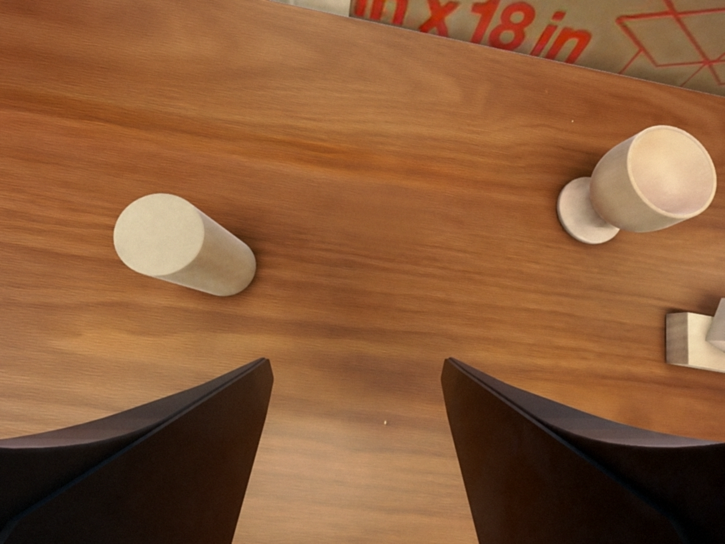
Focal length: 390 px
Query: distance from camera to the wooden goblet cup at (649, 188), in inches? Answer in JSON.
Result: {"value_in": 8.1}
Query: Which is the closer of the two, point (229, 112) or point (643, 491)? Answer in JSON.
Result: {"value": "point (643, 491)"}
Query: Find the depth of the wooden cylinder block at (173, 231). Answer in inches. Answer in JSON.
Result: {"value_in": 5.6}
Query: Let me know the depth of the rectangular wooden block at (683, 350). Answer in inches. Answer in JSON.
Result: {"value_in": 8.5}
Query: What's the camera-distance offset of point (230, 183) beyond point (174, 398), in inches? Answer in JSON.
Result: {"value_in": 5.3}
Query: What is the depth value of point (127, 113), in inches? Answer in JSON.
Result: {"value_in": 8.3}
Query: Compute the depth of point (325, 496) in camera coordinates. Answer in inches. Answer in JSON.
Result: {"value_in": 7.5}
